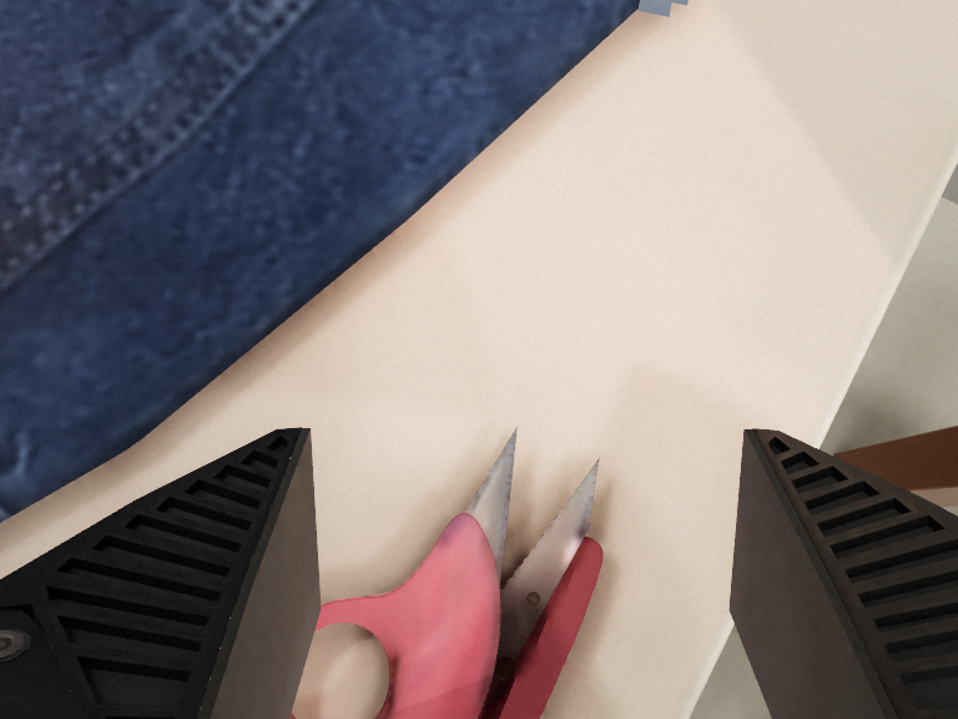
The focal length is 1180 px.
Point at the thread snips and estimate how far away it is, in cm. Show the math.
Pixel: (458, 635)
Edge pixels: (381, 706), (591, 515)
Apparent size = √((591 - 381)² + (706 - 515)²) = 284 px
Actual size ≈ 4.8 cm
Distance = focal length · actual size / apparent size = 1180 · 4.8 / 284 = 19.9 cm
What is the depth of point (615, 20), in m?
0.220
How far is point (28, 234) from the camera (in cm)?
20.5
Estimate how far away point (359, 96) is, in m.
0.213
